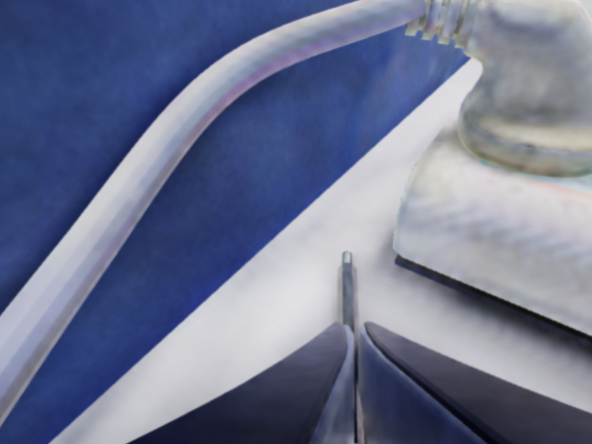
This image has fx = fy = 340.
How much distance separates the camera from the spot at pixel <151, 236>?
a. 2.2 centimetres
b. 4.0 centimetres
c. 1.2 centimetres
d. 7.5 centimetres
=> d
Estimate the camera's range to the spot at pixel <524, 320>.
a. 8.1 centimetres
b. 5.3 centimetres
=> a
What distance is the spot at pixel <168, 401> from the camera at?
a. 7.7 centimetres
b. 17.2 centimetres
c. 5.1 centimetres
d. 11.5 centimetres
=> a
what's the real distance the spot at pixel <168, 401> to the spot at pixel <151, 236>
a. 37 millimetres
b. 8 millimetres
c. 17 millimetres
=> a
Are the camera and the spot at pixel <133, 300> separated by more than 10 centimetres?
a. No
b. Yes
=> a
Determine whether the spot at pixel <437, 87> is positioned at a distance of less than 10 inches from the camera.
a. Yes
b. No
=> a
